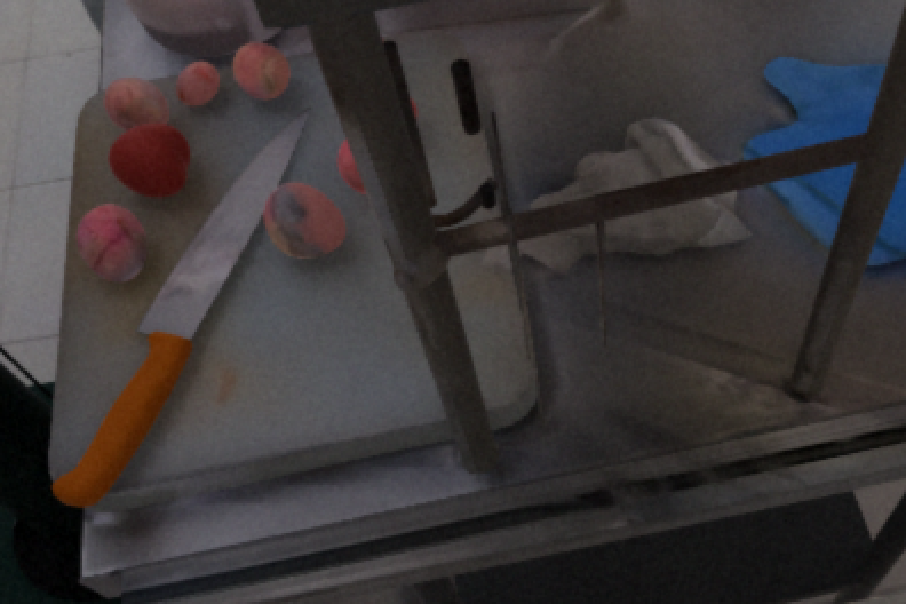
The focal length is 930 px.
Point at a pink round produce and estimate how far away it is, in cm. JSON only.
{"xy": [307, 229], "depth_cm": 67.8}
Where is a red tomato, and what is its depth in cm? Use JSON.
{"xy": [142, 152], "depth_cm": 70.7}
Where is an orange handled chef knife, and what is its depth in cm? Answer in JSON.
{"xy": [202, 289], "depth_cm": 69.4}
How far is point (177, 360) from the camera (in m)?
0.66
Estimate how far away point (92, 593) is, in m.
1.27
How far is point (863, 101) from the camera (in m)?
0.77
